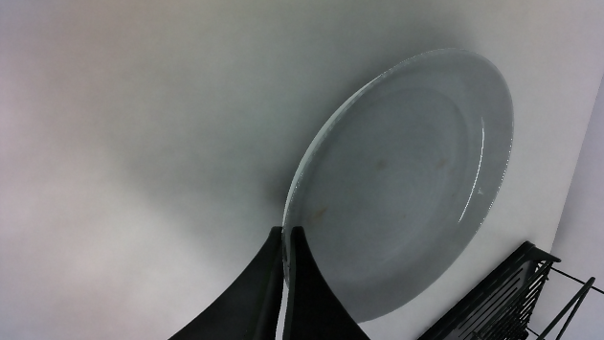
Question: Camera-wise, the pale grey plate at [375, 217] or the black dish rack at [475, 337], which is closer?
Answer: the pale grey plate

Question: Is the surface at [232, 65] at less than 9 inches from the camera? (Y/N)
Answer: Y

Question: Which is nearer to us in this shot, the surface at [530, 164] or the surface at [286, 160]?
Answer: the surface at [286, 160]

